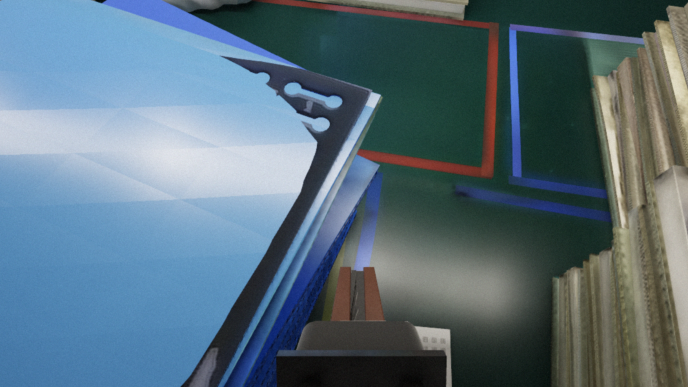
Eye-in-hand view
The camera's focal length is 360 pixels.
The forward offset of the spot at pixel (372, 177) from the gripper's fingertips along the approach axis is 190 millimetres.
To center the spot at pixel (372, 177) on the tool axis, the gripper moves 16 millimetres right and 35 millimetres down.
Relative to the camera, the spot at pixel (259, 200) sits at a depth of 220 millimetres.
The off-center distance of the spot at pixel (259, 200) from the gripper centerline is 60 millimetres left.
